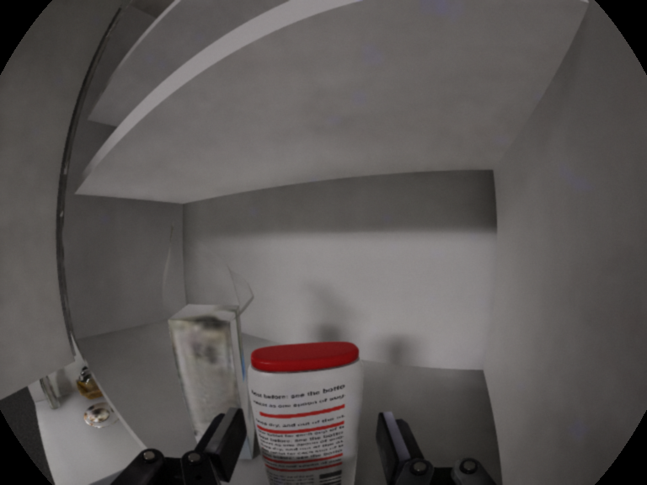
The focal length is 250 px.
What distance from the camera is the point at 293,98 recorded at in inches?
4.90

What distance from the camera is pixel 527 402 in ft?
0.32

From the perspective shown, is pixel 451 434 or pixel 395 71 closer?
pixel 395 71

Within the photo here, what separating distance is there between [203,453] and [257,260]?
0.33 meters

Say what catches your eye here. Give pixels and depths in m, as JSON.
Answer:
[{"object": "carton", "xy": [212, 305], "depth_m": 0.129}, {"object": "white container", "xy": [312, 439], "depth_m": 0.086}]

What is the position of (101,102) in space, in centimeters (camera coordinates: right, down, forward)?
(-34.0, -21.5, 23.3)

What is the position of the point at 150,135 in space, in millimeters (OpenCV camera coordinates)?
(-130, -81, 145)

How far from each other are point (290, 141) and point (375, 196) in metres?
0.14

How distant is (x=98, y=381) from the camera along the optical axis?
0.18 metres

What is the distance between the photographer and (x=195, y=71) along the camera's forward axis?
92mm

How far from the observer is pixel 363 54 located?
0.09 meters

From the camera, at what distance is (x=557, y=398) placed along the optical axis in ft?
0.22

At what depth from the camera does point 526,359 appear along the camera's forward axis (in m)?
0.12

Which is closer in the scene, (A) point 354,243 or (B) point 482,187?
(B) point 482,187

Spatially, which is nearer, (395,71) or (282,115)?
(395,71)

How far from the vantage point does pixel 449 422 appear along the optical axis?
163 mm

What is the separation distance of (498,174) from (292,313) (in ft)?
1.07

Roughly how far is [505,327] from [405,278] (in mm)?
132
